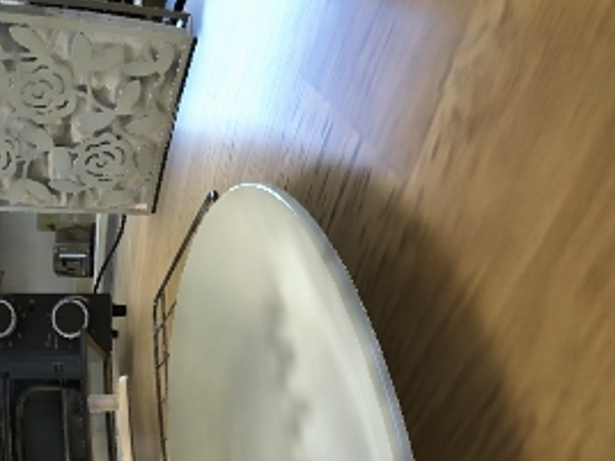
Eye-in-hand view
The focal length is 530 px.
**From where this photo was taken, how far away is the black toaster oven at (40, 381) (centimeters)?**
70 centimeters.

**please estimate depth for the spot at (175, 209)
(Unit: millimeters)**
323 millimeters.

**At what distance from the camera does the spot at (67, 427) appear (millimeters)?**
689 millimeters.

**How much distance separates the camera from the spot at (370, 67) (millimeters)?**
112 millimeters.

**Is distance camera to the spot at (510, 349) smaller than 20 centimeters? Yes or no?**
Yes.

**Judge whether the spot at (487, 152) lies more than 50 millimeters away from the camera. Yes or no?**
Yes.

